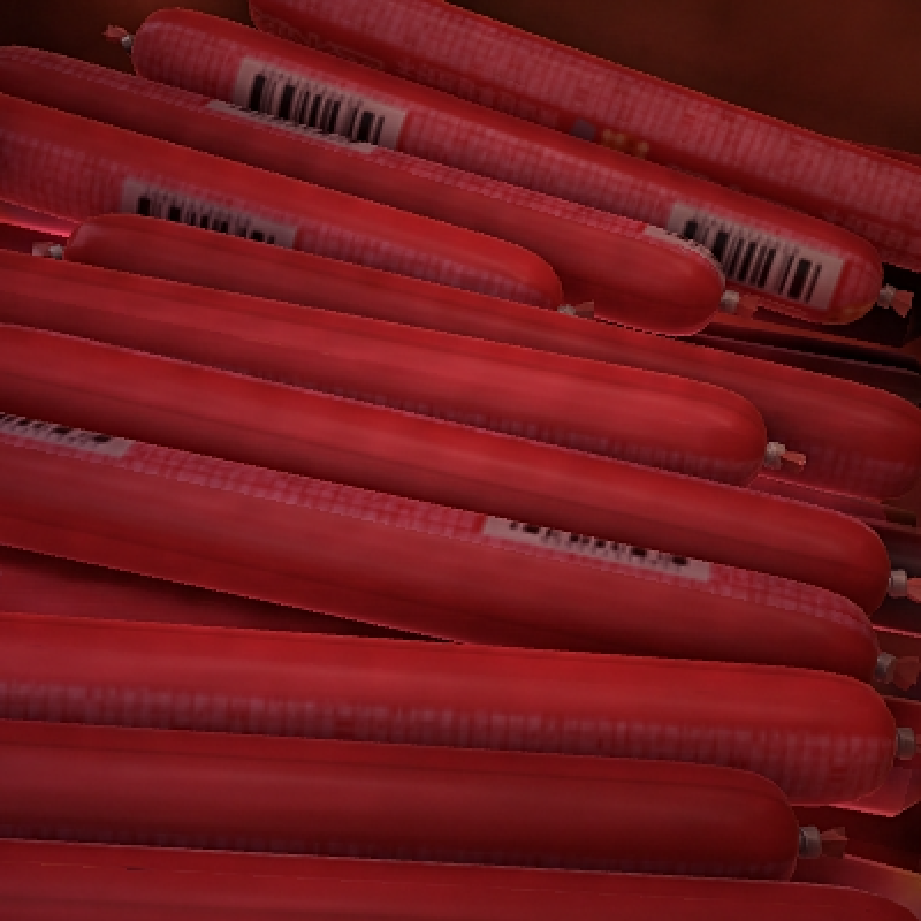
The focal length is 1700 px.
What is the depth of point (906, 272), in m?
0.316
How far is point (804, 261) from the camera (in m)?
0.289
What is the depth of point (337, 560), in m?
0.223
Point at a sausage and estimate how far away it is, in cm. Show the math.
Pixel: (61, 503)
Endpoints: (367, 621), (394, 495)
Size in the image = sqrt((394 - 367)^2 + (621 - 495)^2) = 129 px
Actual size: about 1.7 cm
Depth = focal length * actual size / size in the image = 1700 * 1.7 / 129 = 22.4 cm
